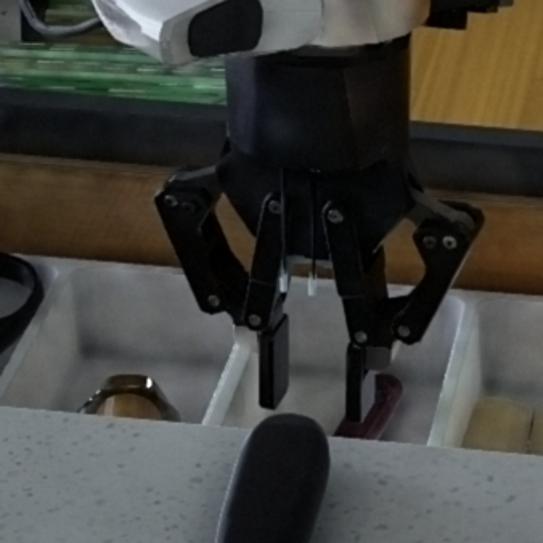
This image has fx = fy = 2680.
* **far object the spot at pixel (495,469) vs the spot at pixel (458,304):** the spot at pixel (458,304)
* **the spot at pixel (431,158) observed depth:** 1.228 metres
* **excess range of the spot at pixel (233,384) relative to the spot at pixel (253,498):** 0.327 metres
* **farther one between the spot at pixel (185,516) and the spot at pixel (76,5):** the spot at pixel (76,5)
